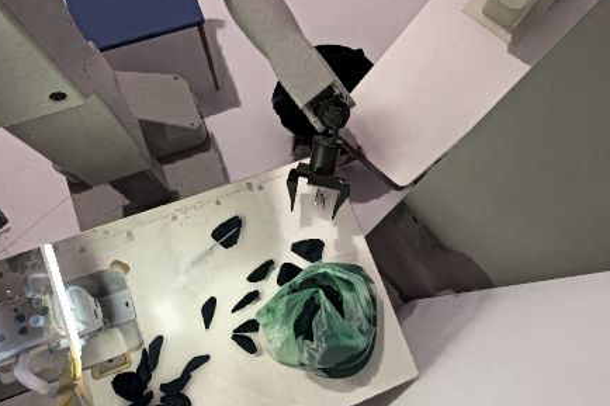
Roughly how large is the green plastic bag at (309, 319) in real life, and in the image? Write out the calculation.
Physical span ≈ 23.9 cm
Endpoints: (255, 319), (376, 319)
Span in the image = 376 − 255 = 121 px
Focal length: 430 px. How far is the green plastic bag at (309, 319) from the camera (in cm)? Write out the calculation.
Depth = focal length × physical span ÷ span in the image = 430 × 23.9 ÷ 121 = 84.9 cm
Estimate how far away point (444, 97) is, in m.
1.09
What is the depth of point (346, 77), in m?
1.53
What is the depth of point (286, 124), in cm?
150.6
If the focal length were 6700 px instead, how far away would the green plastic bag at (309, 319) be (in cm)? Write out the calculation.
Depth = focal length × physical span ÷ span in the image = 6700 × 23.9 ÷ 121 = 1323.4 cm
